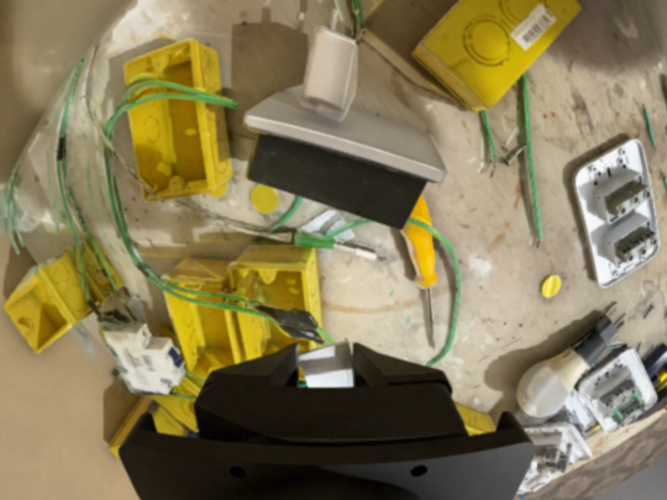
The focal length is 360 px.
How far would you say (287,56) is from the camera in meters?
0.225

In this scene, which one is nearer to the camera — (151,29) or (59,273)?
(151,29)

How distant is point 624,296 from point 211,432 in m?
0.367

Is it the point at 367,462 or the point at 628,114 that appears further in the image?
the point at 628,114

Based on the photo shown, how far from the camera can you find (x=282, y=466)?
0.066m

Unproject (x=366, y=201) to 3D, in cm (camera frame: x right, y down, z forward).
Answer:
(1.9, -2.7, 20.2)

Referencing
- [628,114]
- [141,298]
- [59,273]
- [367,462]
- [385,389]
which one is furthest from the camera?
[141,298]

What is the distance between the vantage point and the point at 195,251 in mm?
294

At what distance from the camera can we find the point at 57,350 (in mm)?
305

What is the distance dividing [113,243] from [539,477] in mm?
580

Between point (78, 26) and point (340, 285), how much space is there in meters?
0.310

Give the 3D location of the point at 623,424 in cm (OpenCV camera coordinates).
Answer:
(32.9, 20.1, 27.9)

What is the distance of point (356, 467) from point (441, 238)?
199mm

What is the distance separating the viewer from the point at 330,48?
16.5cm

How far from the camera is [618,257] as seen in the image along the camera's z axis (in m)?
0.235

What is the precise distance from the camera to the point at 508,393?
323mm

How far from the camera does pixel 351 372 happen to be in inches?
6.87
